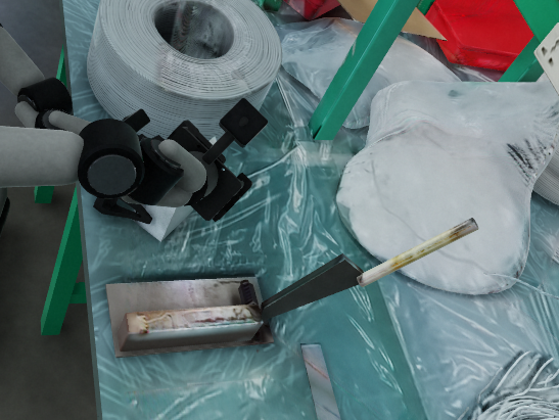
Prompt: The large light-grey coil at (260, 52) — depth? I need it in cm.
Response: 120.9

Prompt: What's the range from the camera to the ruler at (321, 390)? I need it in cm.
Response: 102.8

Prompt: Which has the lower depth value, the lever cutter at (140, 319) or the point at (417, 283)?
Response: lever cutter at (140, 319)

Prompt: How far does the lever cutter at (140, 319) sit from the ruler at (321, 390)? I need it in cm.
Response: 27.9

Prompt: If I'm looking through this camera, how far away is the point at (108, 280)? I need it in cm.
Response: 101.1

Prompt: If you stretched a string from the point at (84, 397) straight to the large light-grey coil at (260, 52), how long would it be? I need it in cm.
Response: 91.8

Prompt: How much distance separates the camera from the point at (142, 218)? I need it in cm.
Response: 105.3

